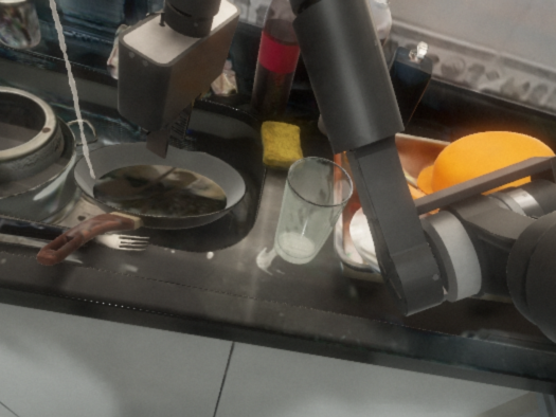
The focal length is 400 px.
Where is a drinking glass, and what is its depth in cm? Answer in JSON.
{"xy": [325, 192], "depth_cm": 50.9}
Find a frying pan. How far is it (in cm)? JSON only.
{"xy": [190, 177], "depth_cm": 77.1}
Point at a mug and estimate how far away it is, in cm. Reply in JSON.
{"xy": [7, 19], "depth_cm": 60.0}
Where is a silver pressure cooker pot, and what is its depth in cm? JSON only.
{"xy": [1, 143], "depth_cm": 59.2}
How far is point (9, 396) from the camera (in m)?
0.84
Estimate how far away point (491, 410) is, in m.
0.74
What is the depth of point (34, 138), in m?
0.60
